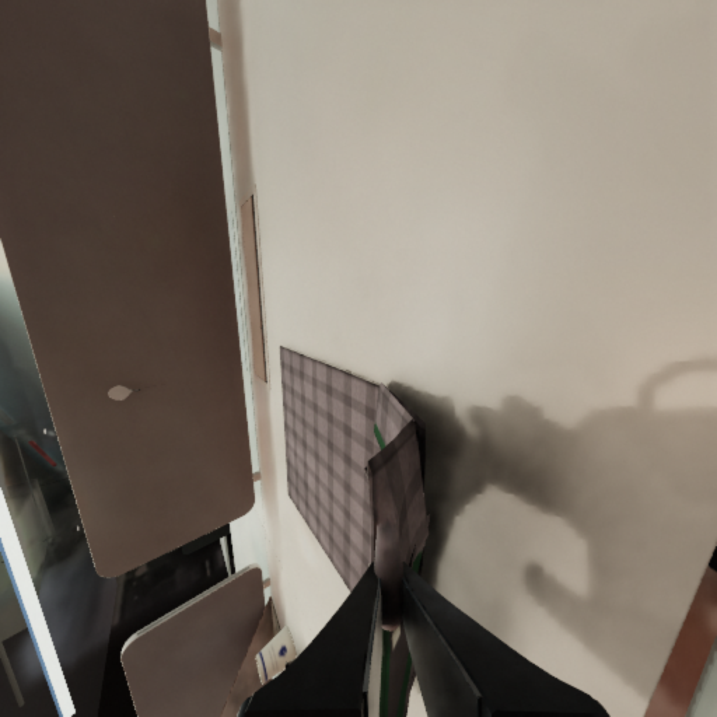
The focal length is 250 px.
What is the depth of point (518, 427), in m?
0.154
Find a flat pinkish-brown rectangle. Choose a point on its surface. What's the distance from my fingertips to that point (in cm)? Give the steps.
Where the fingertips would meet: pixel (387, 567), depth ≈ 12.6 cm
Flat pinkish-brown rectangle: pixel (255, 326), depth ≈ 56.0 cm
Ahead = object depth - fingertip depth = 56.0 - 12.6 = 43.4 cm
Right of the fingertips ≈ -24.6 cm
Down from the fingertips ≈ -17.7 cm
Distance = sqrt(ahead^2 + right^2 + down^2) = sqrt(43.4^2 + (-24.6)^2 + (-17.7)^2) = 52.9 cm
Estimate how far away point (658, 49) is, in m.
0.096
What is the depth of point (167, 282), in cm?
50.9
